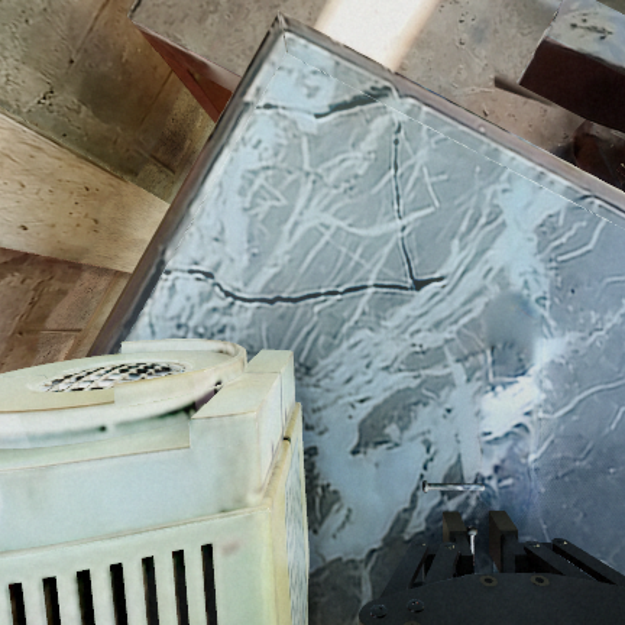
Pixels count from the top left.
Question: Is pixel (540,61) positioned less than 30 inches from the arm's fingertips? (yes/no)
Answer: yes

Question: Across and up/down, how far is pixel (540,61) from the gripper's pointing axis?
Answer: right by 4.9 inches and up by 13.8 inches

